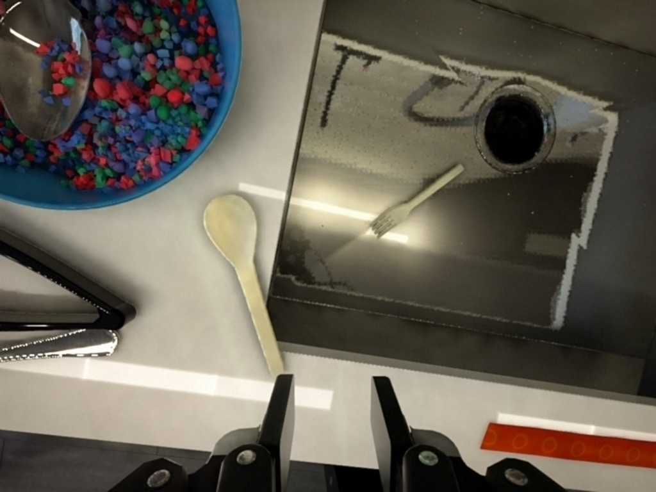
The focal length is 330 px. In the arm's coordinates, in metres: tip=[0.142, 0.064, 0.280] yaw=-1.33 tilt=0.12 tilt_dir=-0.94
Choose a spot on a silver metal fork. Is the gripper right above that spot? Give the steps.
Silver metal fork: at (100, 339)
Going straight down, the gripper lands at: (302, 271)
Offset right in the image ≈ -0.152 m
Offset up in the image ≈ -0.017 m
Image right, in the arm's axes = (cos(yaw), sin(yaw)) = (cos(-1.33), sin(-1.33)) = (0.238, -0.971)
Image up, in the arm's axes = (-sin(yaw), cos(yaw)) = (0.971, 0.238)
Move = offset right × image right + offset up × image up = -0.152 × (0.238, -0.971) + (-0.017) × (0.971, 0.238) = (-0.053, 0.144) m
Goal = tip + move = (0.142, 0.064) + (-0.053, 0.144) = (0.089, 0.208) m
Length of the move = √((-0.053)² + 0.144²) = 0.153 m
Lined up (within 0.02 m)? 0.153 ≥ 0.02, so no
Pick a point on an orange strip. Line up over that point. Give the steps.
Orange strip: at (507, 433)
Going straight down, the gripper lands at: (302, 271)
Offset right in the image ≈ 0.164 m
Offset up in the image ≈ -0.113 m
Image right, in the arm's axes = (cos(yaw), sin(yaw)) = (cos(-1.33), sin(-1.33)) = (0.238, -0.971)
Image up, in the arm's axes = (-sin(yaw), cos(yaw)) = (0.971, 0.238)
Move = offset right × image right + offset up × image up = 0.164 × (0.238, -0.971) + (-0.113) × (0.971, 0.238) = (-0.071, -0.186) m
Goal = tip + move = (0.142, 0.064) + (-0.071, -0.186) = (0.071, -0.122) m
Length of the move = √((-0.071)² + (-0.186)²) = 0.199 m
Lined up to begin with (within 0.02 m)? 0.199 ≥ 0.02, so no
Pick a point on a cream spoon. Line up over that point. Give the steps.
Cream spoon: at (229, 232)
Going straight down, the gripper lands at: (302, 271)
Offset right in the image ≈ -0.060 m
Offset up in the image ≈ 0.059 m
Image right, in the arm's axes = (cos(yaw), sin(yaw)) = (cos(-1.33), sin(-1.33)) = (0.238, -0.971)
Image up, in the arm's axes = (-sin(yaw), cos(yaw)) = (0.971, 0.238)
Move = offset right × image right + offset up × image up = -0.060 × (0.238, -0.971) + 0.059 × (0.971, 0.238) = (0.043, 0.072) m
Goal = tip + move = (0.142, 0.064) + (0.043, 0.072) = (0.185, 0.136) m
Length of the move = √(0.043² + 0.072²) = 0.084 m
Lined up to begin with (within 0.02 m)? 0.084 ≥ 0.02, so no
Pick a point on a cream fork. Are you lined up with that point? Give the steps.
Cream fork: at (392, 214)
Going straight down, the gripper lands at: (302, 271)
Offset right in the image ≈ 0.117 m
Offset up in the image ≈ 0.072 m
Image right, in the arm's axes = (cos(yaw), sin(yaw)) = (cos(-1.33), sin(-1.33)) = (0.238, -0.971)
Image up, in the arm's axes = (-sin(yaw), cos(yaw)) = (0.971, 0.238)
Move = offset right × image right + offset up × image up = 0.117 × (0.238, -0.971) + 0.072 × (0.971, 0.238) = (0.098, -0.096) m
Goal = tip + move = (0.142, 0.064) + (0.098, -0.096) = (0.240, -0.032) m
Length of the move = √(0.098² + (-0.096)²) = 0.137 m
Lined up (within 0.02 m)? 0.137 ≥ 0.02, so no
